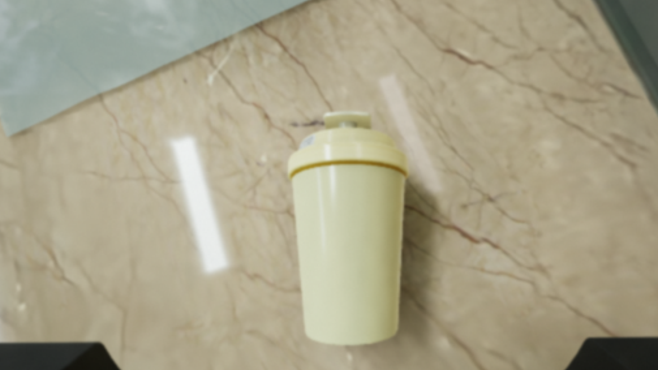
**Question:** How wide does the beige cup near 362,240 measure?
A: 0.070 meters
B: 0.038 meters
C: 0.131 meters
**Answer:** A

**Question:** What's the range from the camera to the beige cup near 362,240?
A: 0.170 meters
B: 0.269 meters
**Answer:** A

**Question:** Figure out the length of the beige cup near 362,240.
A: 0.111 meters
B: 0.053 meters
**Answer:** A

